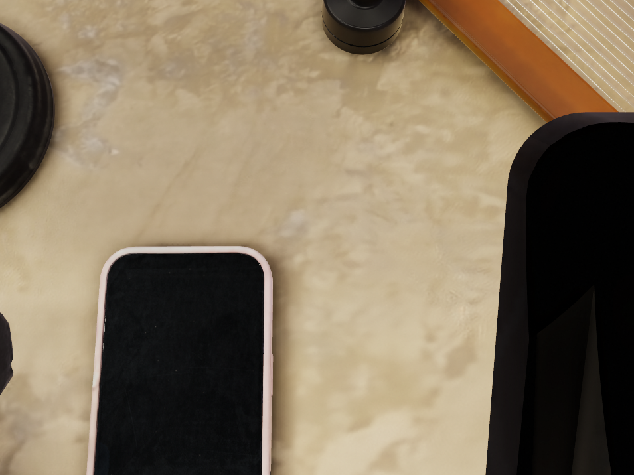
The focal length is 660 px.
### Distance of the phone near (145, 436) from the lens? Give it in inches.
~10.8 in

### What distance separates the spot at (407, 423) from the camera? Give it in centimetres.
~28.9 cm

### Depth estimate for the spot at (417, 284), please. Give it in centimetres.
~30.5 cm

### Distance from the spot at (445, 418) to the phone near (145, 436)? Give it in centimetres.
~12.9 cm

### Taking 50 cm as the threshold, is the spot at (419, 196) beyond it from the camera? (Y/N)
N

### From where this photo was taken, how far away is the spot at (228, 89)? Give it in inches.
~12.9 in

